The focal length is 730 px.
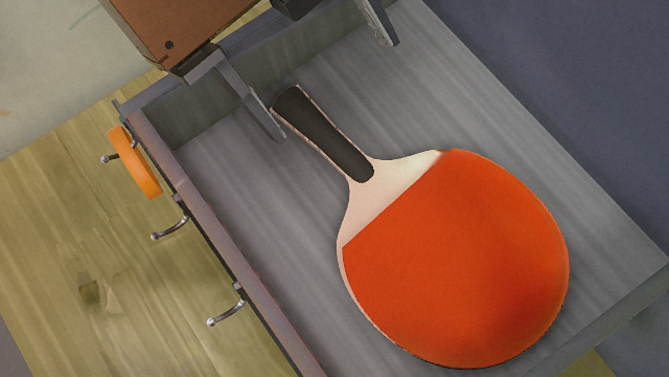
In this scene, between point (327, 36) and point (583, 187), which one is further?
point (327, 36)

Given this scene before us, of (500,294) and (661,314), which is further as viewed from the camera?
(661,314)

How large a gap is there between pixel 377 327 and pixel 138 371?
449 mm

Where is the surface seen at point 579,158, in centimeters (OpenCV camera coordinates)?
(19.3, -2.3, 57.9)

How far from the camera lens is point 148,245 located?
916 millimetres

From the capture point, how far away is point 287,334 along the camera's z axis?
454 mm

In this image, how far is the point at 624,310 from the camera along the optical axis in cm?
44.1

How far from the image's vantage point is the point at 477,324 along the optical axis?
50.7 cm

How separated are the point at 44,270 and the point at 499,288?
626 mm

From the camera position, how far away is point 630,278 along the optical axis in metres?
0.522

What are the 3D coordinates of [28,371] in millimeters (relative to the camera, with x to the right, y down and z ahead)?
(-680, 406, 1632)

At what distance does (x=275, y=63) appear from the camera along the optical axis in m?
0.585

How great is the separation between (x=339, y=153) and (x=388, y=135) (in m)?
0.049

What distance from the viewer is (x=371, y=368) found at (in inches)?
20.37

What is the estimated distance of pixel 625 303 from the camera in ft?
1.450

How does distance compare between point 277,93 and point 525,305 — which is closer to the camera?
point 525,305

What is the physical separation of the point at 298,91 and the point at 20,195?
54.6 cm
